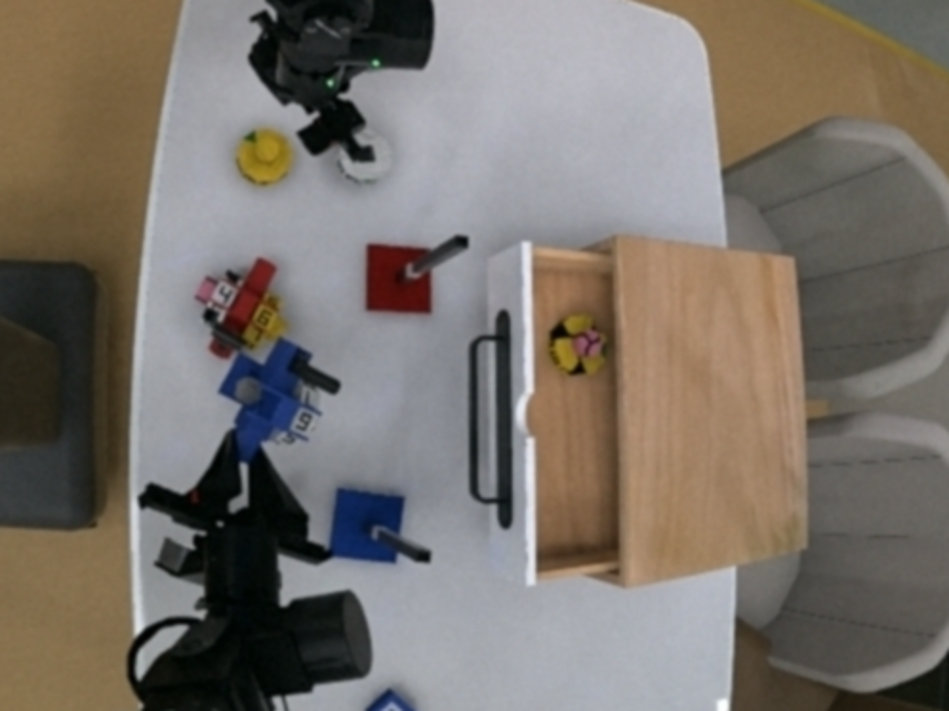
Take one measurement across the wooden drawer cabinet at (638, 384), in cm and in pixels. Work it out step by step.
Physical size ≈ 34.5 cm
Endpoints: (638, 236), (638, 586)
Size in the image = 586 − 236 = 350 px
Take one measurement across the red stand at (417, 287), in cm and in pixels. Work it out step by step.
Physical size ≈ 7.7 cm
Endpoints: (417, 247), (417, 314)
Size in the image = 314 − 247 = 67 px
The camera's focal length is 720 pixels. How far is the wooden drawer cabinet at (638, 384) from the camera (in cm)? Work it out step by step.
Distance = focal length × physical size / size in the image = 720 × 34.5 / 350 = 71.0 cm
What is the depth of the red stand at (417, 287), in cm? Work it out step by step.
Distance = focal length × physical size / size in the image = 720 × 7.7 / 67 = 82.7 cm
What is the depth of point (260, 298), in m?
0.696
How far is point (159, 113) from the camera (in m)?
1.439
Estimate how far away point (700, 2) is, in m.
2.248
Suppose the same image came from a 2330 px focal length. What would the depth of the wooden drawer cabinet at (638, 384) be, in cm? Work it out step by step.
Distance = focal length × physical size / size in the image = 2330 × 34.5 / 350 = 229.7 cm
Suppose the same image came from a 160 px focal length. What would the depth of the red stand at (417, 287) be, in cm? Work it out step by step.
Distance = focal length × physical size / size in the image = 160 × 7.7 / 67 = 18.4 cm
